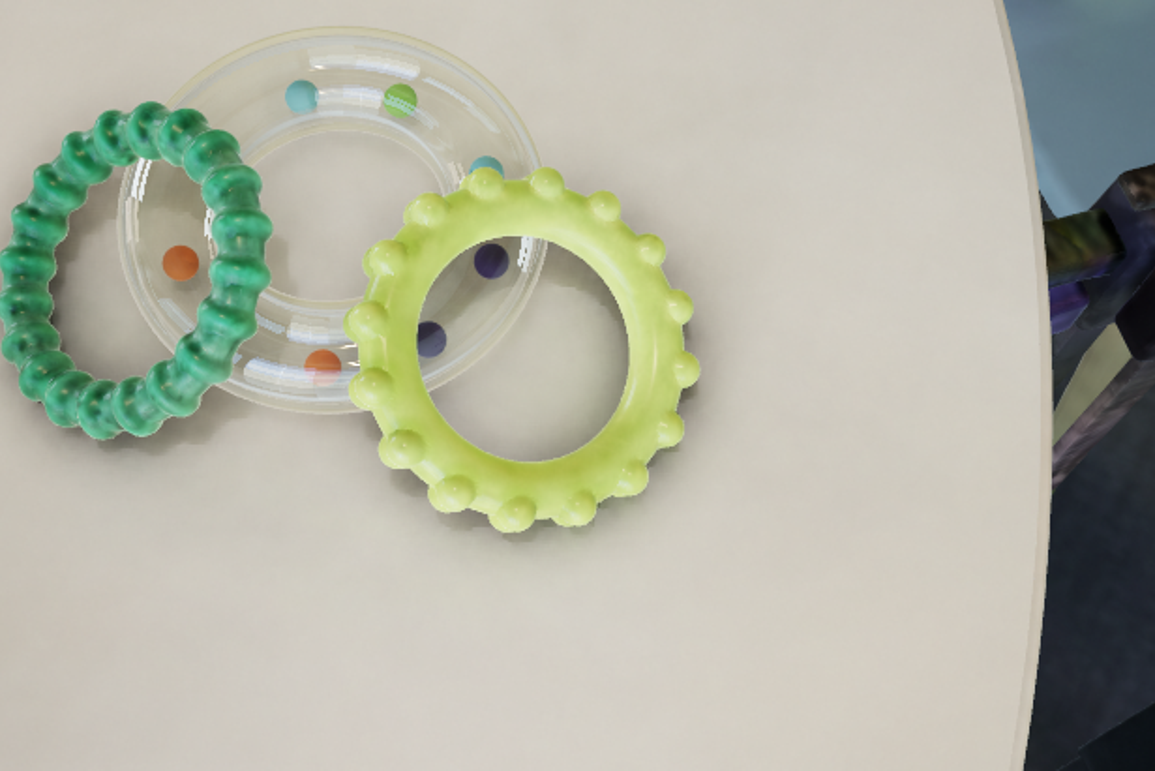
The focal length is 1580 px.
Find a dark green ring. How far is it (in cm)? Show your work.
Pixel: (30, 256)
Opposite edges: (85, 431), (183, 107)
Apparent size = √((183 − 85)² + (431 − 107)²) = 338 px
Physical size ≈ 6.2 cm
Distance from the camera = focal length × physical size / apparent size = 1580 × 6.2 / 338 = 29.0 cm
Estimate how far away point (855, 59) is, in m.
0.341
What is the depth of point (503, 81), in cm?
33.6
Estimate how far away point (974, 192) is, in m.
0.327
